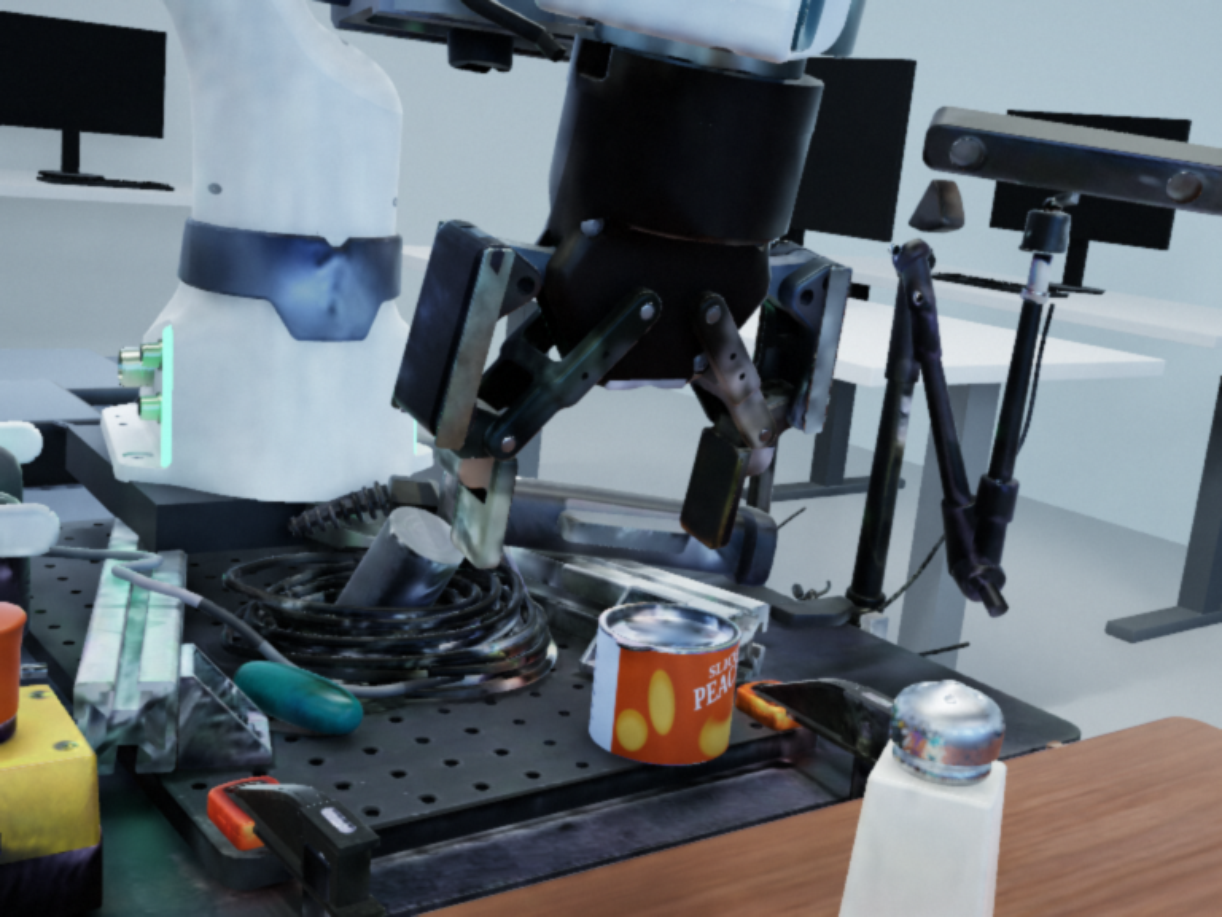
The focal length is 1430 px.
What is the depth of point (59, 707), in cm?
52.8
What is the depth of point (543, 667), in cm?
71.4
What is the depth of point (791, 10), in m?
0.330
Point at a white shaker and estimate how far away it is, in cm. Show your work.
Location: (926, 804)
Opposite edges: (864, 795), (1002, 808)
Span in pixels = sqrt((1002 - 864)^2 + (808 - 795)^2) = 139 px
Physical span: about 3.3 cm
Depth = focal length * physical span / span in pixels = 1430 * 3.3 / 139 = 33.9 cm
